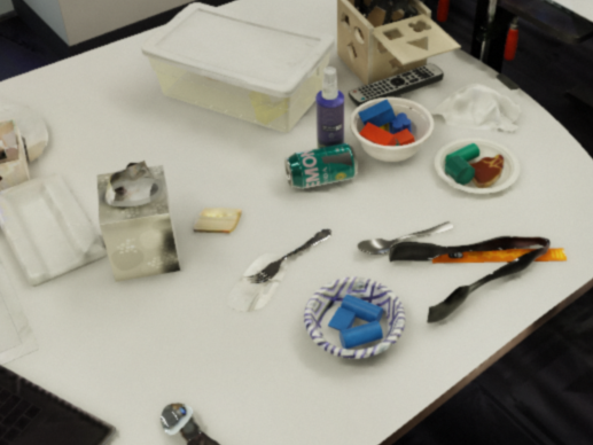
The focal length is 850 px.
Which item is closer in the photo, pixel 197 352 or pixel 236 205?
pixel 197 352

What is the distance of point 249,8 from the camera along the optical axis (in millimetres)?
1969

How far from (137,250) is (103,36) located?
6.404ft

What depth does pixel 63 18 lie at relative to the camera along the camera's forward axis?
2972mm

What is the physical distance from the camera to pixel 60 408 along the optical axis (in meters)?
1.20

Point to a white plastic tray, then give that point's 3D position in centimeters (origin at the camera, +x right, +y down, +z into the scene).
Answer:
[40, 244], at (-42.3, 3.7, 142.6)

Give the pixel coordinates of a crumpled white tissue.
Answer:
(475, 100)

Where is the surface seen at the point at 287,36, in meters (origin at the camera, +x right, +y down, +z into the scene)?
(-0.018, -0.366, 1.671)

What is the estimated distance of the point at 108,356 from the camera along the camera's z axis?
127.7 centimetres

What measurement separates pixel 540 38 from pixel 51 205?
89.57 inches

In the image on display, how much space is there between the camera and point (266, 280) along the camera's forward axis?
1.36 m

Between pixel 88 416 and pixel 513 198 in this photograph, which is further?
pixel 513 198

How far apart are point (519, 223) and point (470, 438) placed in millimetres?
751

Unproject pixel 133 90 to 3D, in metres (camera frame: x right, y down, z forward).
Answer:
(-0.333, -0.271, 1.756)

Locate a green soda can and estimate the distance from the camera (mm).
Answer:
[301,176], 1481 mm

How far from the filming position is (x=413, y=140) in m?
1.55

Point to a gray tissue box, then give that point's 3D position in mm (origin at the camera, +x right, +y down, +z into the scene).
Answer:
[134, 228], at (-246, 10, 1309)

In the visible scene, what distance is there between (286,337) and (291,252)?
16.6 centimetres

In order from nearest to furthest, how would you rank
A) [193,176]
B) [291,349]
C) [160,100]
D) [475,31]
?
[291,349] → [193,176] → [160,100] → [475,31]

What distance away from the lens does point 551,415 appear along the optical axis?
202.7 cm

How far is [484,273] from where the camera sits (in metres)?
1.36
